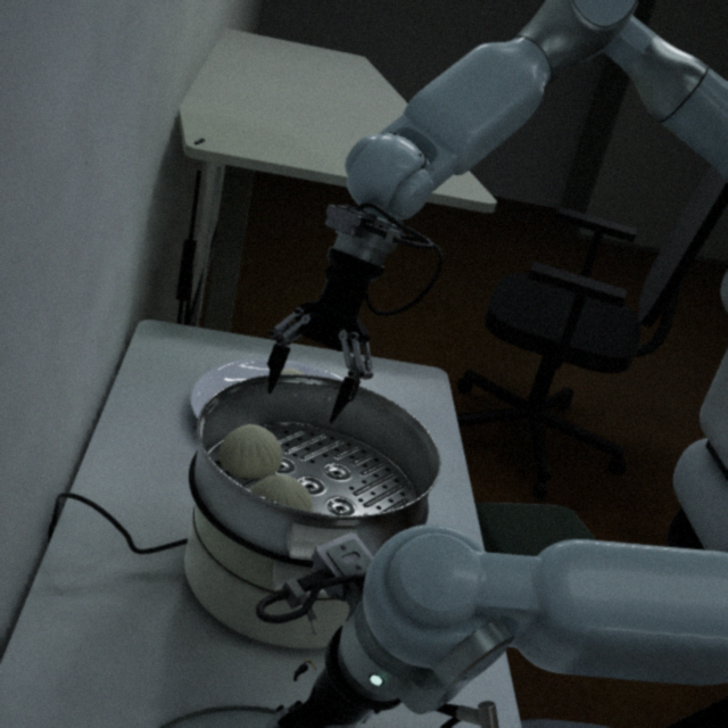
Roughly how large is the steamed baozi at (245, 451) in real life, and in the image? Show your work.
True size ≈ 7.6 cm
Edge pixels: (219, 451), (281, 451)
Size in pixels = 281 − 219 = 62 px
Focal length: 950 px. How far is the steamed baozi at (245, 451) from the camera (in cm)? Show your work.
Depth = focal length × true size ÷ size in pixels = 950 × 7.6 ÷ 62 = 116.5 cm
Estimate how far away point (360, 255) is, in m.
1.08
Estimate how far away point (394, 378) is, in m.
1.76
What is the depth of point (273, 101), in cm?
213.8
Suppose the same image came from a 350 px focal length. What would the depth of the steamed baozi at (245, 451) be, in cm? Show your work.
Depth = focal length × true size ÷ size in pixels = 350 × 7.6 ÷ 62 = 42.9 cm
